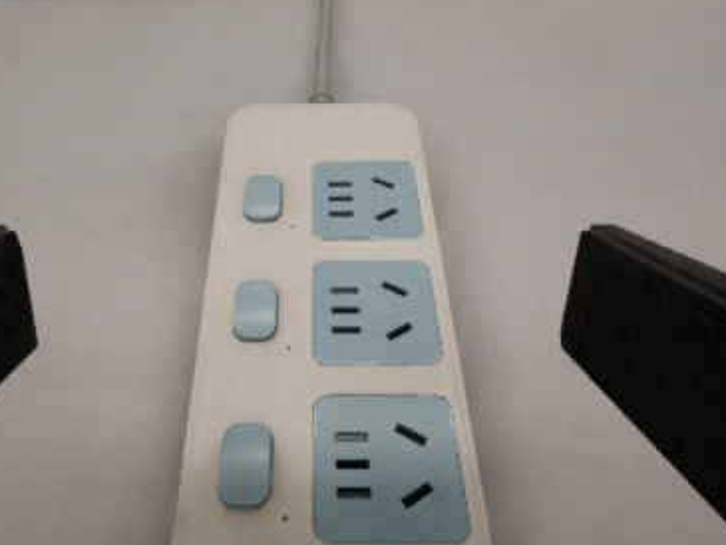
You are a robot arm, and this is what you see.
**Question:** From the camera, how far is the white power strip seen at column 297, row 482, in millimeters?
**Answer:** 120 mm

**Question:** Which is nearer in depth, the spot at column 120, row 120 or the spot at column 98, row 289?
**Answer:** The spot at column 98, row 289

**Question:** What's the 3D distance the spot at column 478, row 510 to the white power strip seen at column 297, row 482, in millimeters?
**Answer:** 40 mm

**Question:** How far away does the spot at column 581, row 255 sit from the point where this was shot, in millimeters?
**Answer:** 95 mm

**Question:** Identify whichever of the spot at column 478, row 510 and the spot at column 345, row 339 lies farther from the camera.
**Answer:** The spot at column 345, row 339

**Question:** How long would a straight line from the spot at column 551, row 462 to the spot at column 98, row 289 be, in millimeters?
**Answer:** 153 mm

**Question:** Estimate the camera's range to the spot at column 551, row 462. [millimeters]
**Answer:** 157 mm

